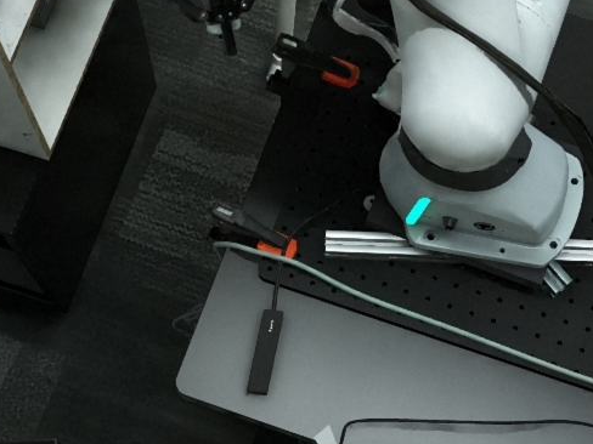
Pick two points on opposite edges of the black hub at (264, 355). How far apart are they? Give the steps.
True span ≈ 9.4 cm
Edge pixels: (256, 394), (274, 310)
Span in pixels = √((274 − 256)² + (394 − 310)²) = 86 px
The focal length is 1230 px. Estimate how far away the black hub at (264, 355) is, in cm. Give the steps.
Distance from the camera = focal length × true span / span in pixels = 1230 × 9.4 / 86 = 134.4 cm
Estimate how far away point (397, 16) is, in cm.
99.1
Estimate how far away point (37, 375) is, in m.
2.243
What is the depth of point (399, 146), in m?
1.300
